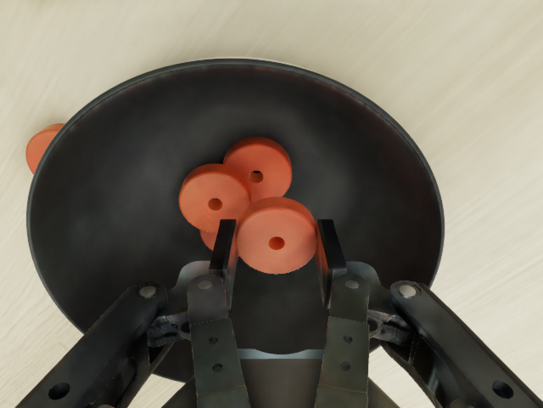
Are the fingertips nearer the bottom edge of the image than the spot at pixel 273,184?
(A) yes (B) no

(A)

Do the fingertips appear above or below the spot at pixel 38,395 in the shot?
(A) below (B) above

(B)

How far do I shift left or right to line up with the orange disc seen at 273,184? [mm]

left: 1 mm

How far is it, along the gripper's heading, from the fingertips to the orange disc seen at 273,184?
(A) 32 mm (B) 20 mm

(A)

